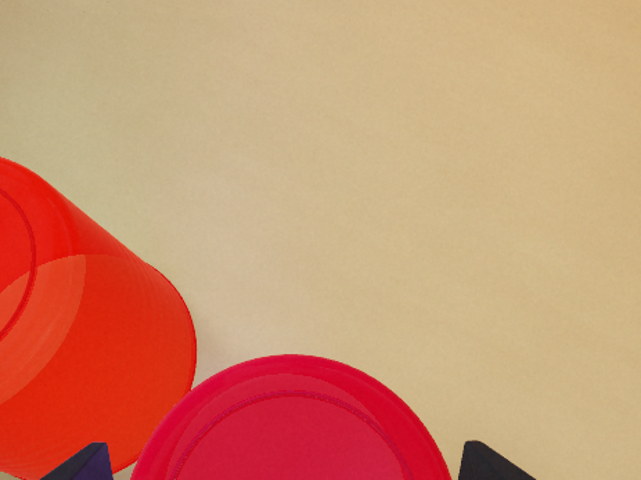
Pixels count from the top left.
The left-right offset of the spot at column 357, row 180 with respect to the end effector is 1.1 in to the right.
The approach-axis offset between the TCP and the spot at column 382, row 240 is 3.8 in.
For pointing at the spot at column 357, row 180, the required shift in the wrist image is up.
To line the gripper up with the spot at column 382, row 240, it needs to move 1.4 in to the right.
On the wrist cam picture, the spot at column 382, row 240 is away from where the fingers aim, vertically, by 0.5 in up.
